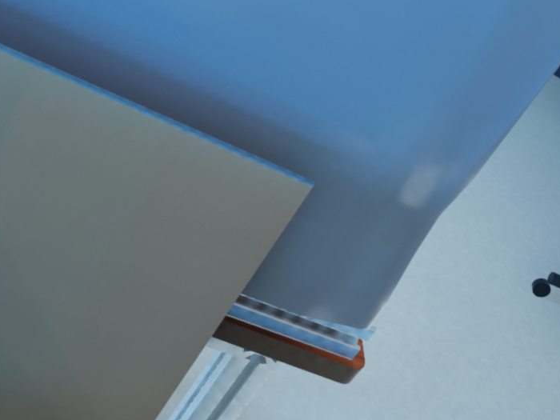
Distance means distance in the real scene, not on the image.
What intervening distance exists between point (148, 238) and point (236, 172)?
7.2 centimetres

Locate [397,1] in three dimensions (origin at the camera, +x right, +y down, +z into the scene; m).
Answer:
(0.066, -0.117, 0.445)

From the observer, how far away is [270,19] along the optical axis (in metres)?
0.45

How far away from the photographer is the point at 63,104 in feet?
1.42

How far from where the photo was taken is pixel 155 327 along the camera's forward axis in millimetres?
534

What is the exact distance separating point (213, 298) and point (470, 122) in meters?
0.20

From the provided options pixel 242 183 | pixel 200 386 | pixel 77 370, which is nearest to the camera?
pixel 242 183

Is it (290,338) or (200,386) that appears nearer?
(290,338)

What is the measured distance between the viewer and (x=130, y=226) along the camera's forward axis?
1.585 ft

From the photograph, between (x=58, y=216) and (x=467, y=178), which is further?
(x=467, y=178)

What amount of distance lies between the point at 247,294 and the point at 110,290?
0.304 ft

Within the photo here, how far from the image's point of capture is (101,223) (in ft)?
1.58

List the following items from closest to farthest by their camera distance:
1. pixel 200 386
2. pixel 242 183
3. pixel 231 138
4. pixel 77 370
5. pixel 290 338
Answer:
pixel 242 183
pixel 231 138
pixel 77 370
pixel 290 338
pixel 200 386

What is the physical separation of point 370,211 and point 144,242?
5.90 inches

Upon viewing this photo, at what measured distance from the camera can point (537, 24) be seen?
0.46 m

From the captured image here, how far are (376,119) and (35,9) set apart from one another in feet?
0.68

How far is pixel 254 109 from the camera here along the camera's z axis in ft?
1.59

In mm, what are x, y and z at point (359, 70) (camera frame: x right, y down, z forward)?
(47, -82, 469)

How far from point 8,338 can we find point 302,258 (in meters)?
0.20

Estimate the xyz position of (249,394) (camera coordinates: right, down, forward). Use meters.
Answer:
(-0.025, 0.154, 0.678)

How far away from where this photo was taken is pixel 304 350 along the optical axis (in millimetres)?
609

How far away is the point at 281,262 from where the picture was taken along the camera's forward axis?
0.54 m

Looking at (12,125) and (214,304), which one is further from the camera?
(214,304)
